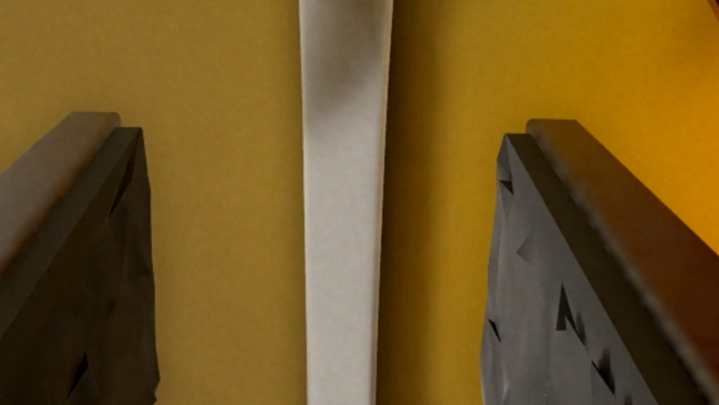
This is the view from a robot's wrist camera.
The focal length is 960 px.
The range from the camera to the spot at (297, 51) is 10.3 cm.
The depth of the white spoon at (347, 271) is 9.9 cm.
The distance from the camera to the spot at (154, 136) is 10.4 cm.
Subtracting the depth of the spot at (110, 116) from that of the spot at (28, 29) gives 2.8 cm.
